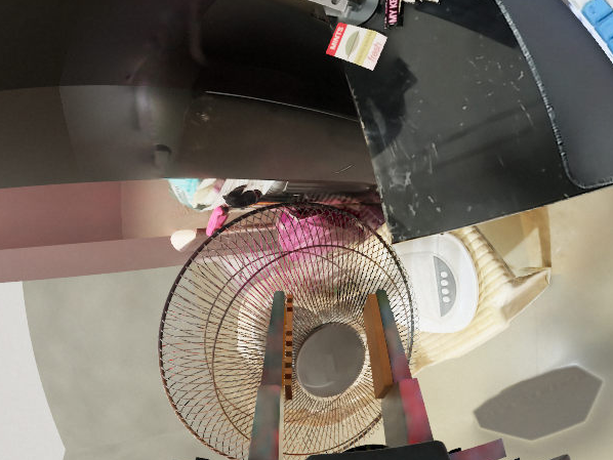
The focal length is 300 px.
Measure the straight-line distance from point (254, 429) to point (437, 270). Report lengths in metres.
About 0.58 metres.

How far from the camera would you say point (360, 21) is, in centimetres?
About 36 centimetres.

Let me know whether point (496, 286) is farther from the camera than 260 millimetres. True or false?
True.

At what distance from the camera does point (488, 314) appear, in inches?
About 20 inches.

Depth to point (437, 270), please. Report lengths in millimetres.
About 573 millimetres.

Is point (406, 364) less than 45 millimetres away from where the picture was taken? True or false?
False.

